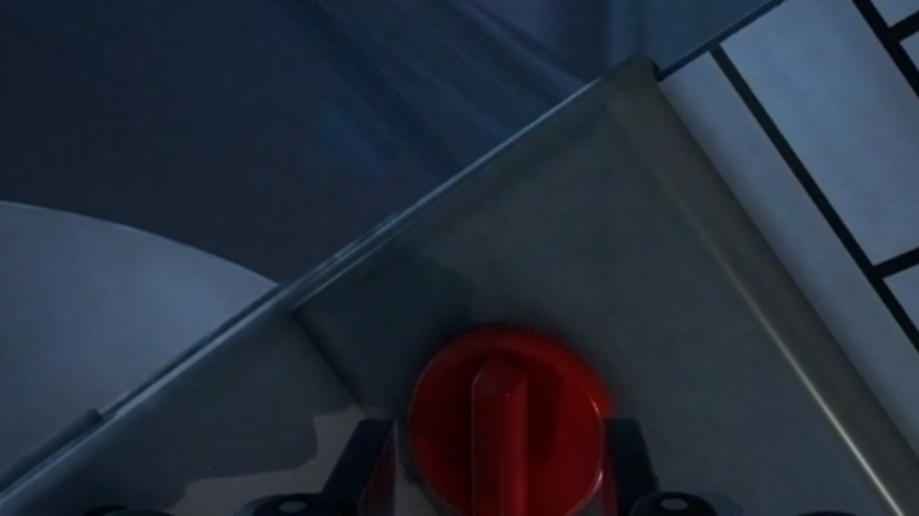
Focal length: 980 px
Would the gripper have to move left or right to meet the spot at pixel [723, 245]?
Right.
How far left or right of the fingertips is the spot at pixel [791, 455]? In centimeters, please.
5.7 centimeters right.
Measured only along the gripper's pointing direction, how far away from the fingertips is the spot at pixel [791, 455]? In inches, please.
0.7 inches.
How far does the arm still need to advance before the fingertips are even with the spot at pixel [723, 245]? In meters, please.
0.017 meters.
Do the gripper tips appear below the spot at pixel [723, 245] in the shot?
Yes.
